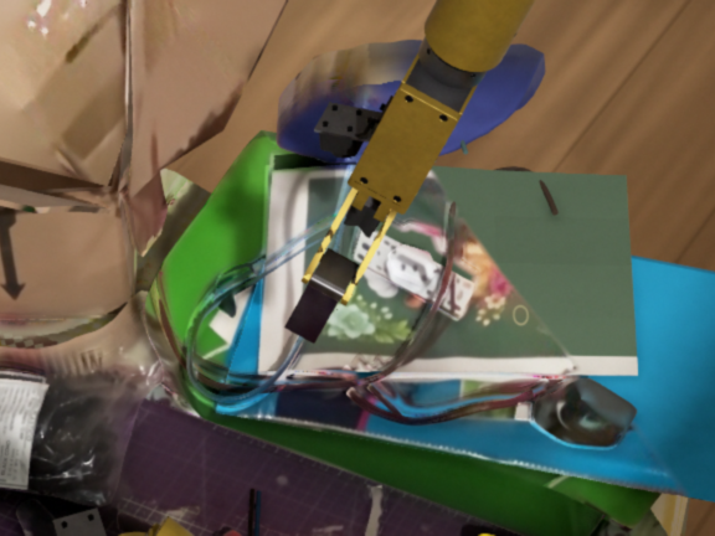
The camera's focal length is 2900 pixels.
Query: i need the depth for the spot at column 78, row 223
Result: 6.7 ft or so.
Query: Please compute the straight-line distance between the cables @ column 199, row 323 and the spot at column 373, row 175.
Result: Approximately 1.0 ft.
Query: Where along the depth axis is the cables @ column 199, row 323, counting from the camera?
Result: Around 6.6 ft.
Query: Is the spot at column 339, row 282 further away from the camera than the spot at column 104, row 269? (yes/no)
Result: no
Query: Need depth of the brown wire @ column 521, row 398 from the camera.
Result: About 6.4 ft from the camera.
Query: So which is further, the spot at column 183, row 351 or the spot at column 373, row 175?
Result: Farther: the spot at column 183, row 351
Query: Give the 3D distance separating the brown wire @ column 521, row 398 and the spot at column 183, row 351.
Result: About 0.8 ft apart.
